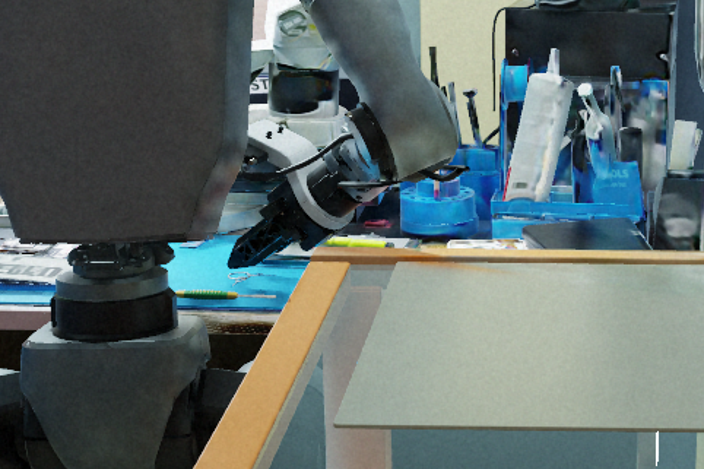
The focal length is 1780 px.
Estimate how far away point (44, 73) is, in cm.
131.7
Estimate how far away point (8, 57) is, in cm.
131.9
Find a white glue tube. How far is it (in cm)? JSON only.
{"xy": [545, 108], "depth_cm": 174.0}
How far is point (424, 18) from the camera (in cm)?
271.1
